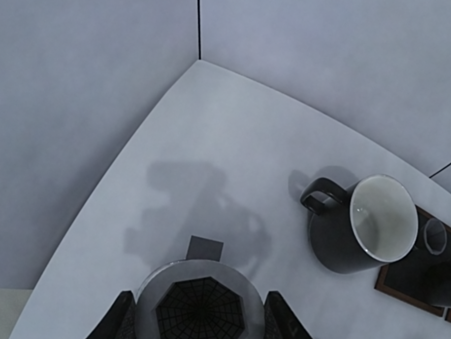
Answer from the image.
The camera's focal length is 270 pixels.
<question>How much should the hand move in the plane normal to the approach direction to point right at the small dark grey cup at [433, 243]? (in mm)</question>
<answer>right by 268, then down by 59</answer>
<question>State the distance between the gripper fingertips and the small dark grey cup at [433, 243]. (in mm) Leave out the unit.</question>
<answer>290</answer>
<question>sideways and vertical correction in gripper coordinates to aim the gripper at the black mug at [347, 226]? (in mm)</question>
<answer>right by 125, then down by 19</answer>
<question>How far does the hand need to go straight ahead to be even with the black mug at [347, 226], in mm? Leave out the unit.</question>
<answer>89</answer>
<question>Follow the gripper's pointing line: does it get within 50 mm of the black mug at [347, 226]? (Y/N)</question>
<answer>N</answer>
